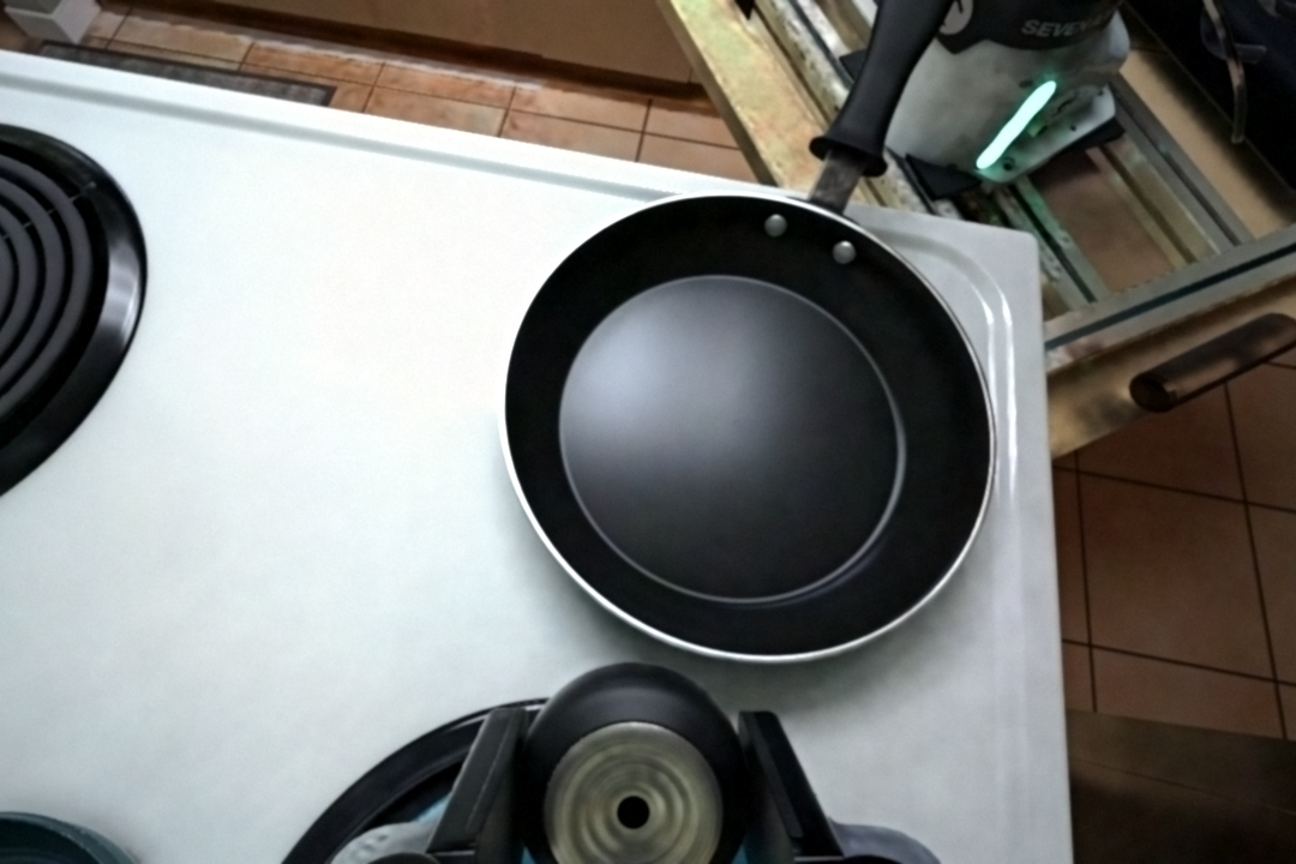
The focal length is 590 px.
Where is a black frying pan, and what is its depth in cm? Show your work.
Position in the image: (727, 489)
Opposite edges: (501, 363), (958, 319)
Apparent size = sqrt((958 - 501)**2 + (363 - 319)**2) = 459 px
Actual size ~ 20.2 cm
Distance = focal length * actual size / apparent size = 590 * 20.2 / 459 = 26.0 cm
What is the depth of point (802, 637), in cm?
22.5
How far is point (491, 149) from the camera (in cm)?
32.8
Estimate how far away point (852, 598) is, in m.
0.241
